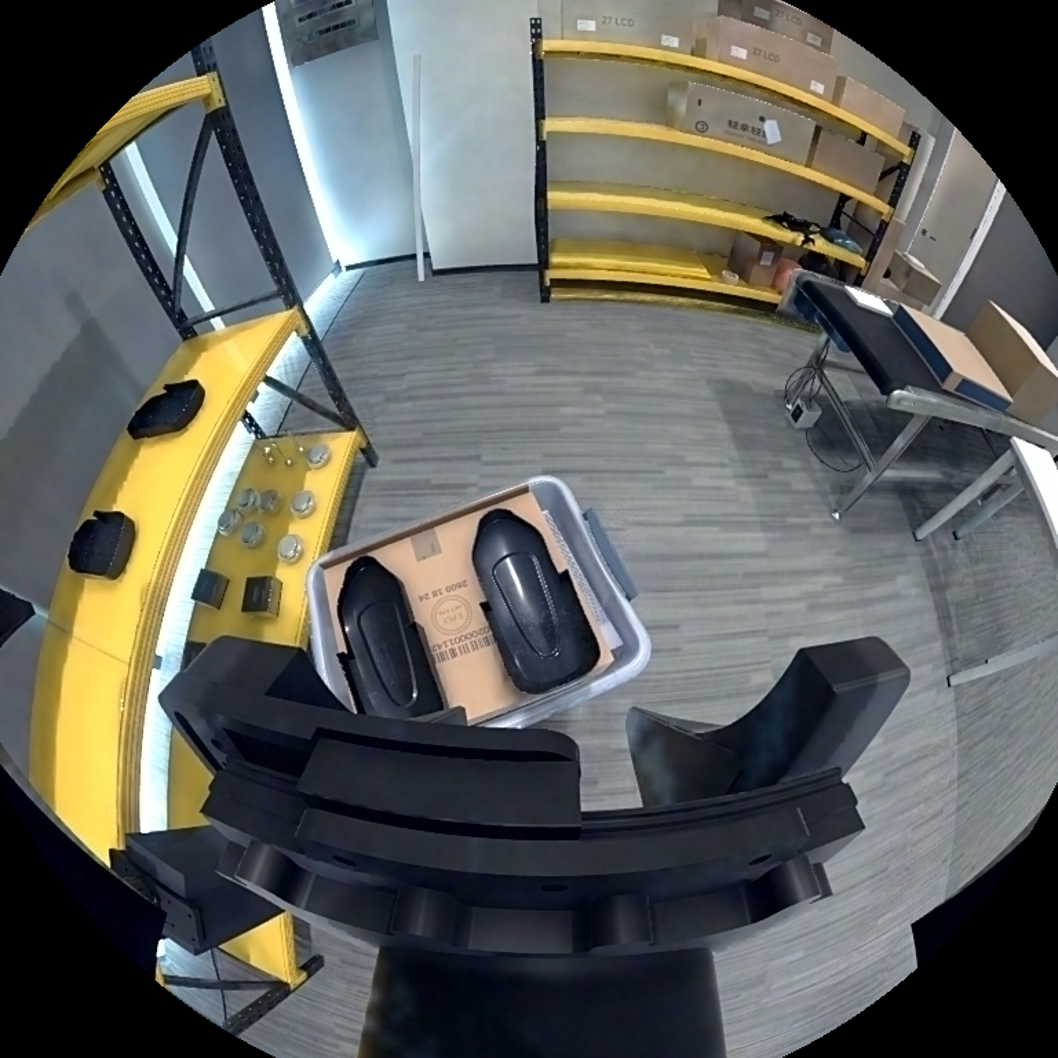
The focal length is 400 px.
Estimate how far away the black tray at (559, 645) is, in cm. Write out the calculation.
Actual span ≈ 14.7 cm
Edge pixels: (485, 616), (572, 580)
Span in pixels = √((572 − 485)² + (616 − 580)²) = 94 px
Distance from the camera = focal length × actual span ÷ span in pixels = 400 × 14.7 ÷ 94 = 62.6 cm
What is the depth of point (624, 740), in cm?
104.2
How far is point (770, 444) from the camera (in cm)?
152.5
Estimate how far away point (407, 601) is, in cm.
61.8
